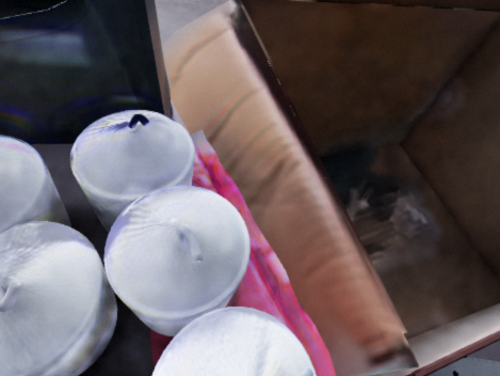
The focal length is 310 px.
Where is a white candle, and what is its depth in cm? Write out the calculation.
Pixel: (146, 257)
Edges: (115, 291), (241, 217)
Span in the image = sqrt((241 - 115)^2 + (291 - 217)^2) = 146 px
Actual span: about 3.8 cm
Distance from the camera = focal length * actual span / span in the image = 310 * 3.8 / 146 = 8.1 cm
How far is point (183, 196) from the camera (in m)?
0.091
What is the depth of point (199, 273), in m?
0.078
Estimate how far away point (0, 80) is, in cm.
11.3
